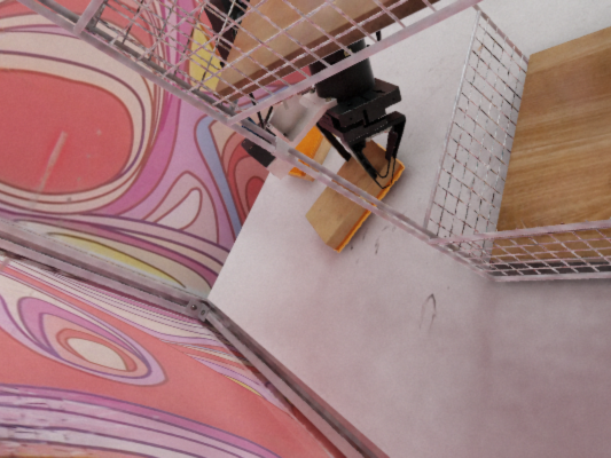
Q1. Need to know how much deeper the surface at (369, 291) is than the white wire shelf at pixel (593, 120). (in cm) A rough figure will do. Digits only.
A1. 13

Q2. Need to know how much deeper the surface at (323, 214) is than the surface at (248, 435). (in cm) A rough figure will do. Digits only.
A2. 12

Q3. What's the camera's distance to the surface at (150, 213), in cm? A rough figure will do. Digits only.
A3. 77

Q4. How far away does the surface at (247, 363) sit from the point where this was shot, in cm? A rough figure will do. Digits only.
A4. 68

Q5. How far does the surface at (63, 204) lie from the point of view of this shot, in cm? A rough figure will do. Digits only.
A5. 71

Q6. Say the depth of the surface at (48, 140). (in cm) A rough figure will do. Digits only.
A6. 68

